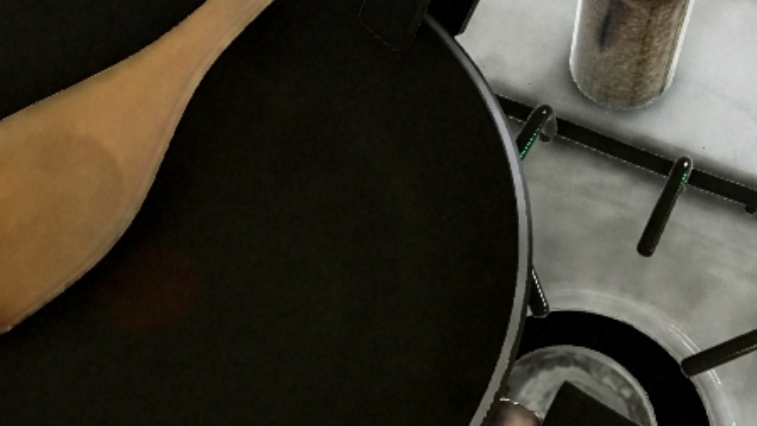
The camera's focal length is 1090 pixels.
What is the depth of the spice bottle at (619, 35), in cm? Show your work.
Physical span ≈ 4.2 cm
Edges: (574, 27), (680, 46)
Span in pixels = √((680 - 574)² + (46 - 27)²) = 108 px
Distance from the camera = focal length × physical span / span in pixels = 1090 × 4.2 / 108 = 42.4 cm
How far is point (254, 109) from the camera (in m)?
0.42
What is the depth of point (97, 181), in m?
0.39
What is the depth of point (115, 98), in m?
0.40
